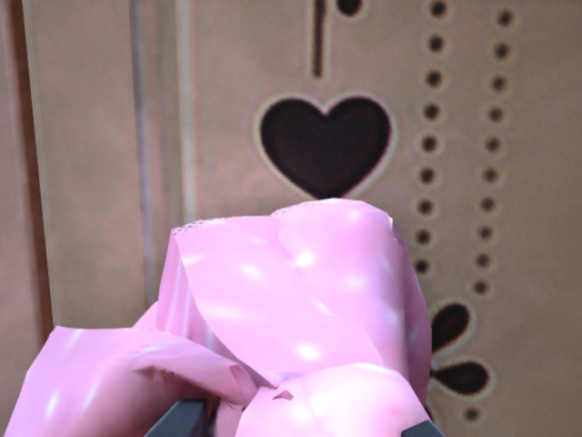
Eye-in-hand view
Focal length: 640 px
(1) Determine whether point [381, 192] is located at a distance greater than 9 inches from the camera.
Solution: No.
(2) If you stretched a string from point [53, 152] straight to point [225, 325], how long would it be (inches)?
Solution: 3.0 inches.
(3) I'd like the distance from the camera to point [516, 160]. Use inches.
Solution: 6.9 inches.
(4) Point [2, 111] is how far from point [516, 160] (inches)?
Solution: 5.2 inches.
